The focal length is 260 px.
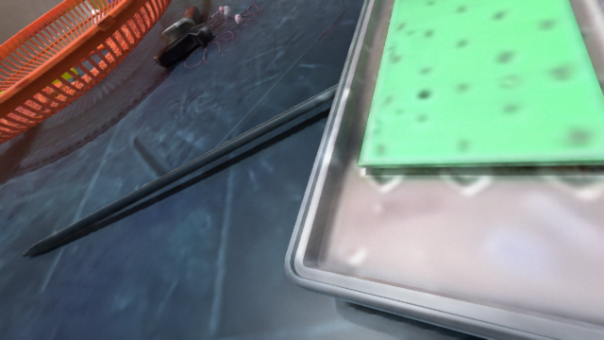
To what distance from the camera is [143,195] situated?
0.137 m

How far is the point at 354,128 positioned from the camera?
8.5 cm

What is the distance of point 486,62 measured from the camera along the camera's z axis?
70 mm

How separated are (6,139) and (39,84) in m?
0.068

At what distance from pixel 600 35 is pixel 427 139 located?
50 mm

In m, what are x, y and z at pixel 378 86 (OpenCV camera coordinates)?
(0.025, -0.027, 0.083)

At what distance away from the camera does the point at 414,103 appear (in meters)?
0.073

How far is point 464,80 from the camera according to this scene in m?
0.070

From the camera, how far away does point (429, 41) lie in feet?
0.277

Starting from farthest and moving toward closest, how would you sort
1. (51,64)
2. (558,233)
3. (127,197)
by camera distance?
(51,64) → (127,197) → (558,233)

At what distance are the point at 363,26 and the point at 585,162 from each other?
0.288 ft

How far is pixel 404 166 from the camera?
0.065m

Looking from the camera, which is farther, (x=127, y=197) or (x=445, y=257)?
(x=127, y=197)

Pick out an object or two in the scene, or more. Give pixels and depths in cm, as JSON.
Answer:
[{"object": "long dark rod", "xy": [301, 110], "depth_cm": 12.1}, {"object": "orange fan grille", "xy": [30, 97], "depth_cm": 18.8}]

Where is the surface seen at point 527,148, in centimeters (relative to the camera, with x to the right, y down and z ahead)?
(4.6, -0.4, 5.3)

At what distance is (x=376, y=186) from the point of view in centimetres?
7.0

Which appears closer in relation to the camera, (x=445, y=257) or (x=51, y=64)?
(x=445, y=257)
